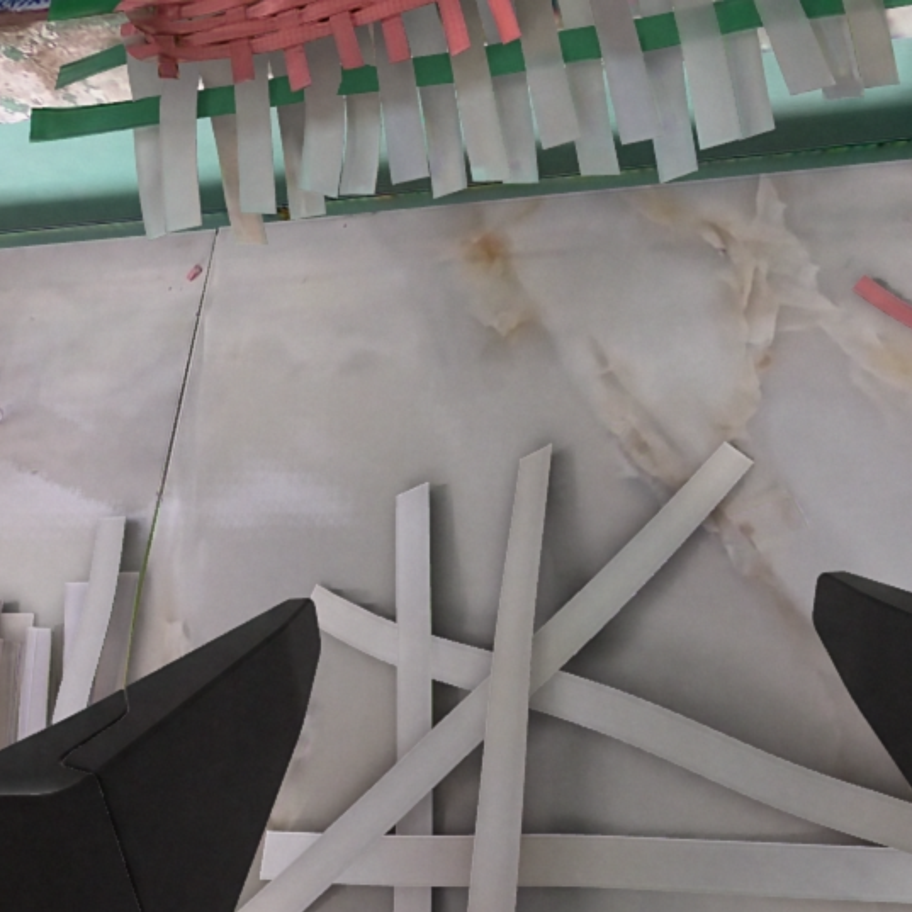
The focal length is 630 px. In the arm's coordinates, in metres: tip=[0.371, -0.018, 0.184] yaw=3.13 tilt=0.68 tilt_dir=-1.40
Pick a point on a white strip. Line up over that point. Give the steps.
White strip: pixel (73, 690)
Spot straight below the gripper: (595, 668)
Gap right in the image: about -0.270 m
Gap up in the image: about 0.005 m (as if seen from straight overhead; perspective puts the point's pixel below the landing spot)
Image right, in the arm's axes = (cos(yaw), sin(yaw)) = (cos(3.13), sin(3.13)) = (-1.000, 0.012)
Image up, in the arm's axes = (-sin(yaw), cos(yaw)) = (-0.012, -1.000)
Move = gap right * image right + gap up * image up = -0.270 * (-1.000, 0.012) + 0.005 * (-0.012, -1.000) = (0.270, -0.008) m
New position = tip + move = (0.371, -0.018) + (0.270, -0.008) = (0.641, -0.026) m
Distance to move = sqrt(0.270^2 + (-0.008)^2) = 0.270 m
Lined up before the move (within 0.02 m)? 0.270 >= 0.02, so no
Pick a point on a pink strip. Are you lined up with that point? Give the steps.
Pink strip: pixel (902, 309)
Spot straight below the gripper: (595, 668)
Gap right in the image: about 0.178 m
Gap up in the image: about 0.172 m
Image right, in the arm's axes = (cos(yaw), sin(yaw)) = (cos(3.13), sin(3.13)) = (-1.000, 0.012)
Image up, in the arm's axes = (-sin(yaw), cos(yaw)) = (-0.012, -1.000)
Move = gap right * image right + gap up * image up = 0.178 * (-1.000, 0.012) + 0.172 * (-0.012, -1.000) = (-0.180, -0.170) m
New position = tip + move = (0.371, -0.018) + (-0.180, -0.170) = (0.191, -0.188) m
Distance to move = sqrt((-0.180)^2 + (-0.170)^2) = 0.248 m
Lined up (within 0.02 m)? 0.248 >= 0.02, so no
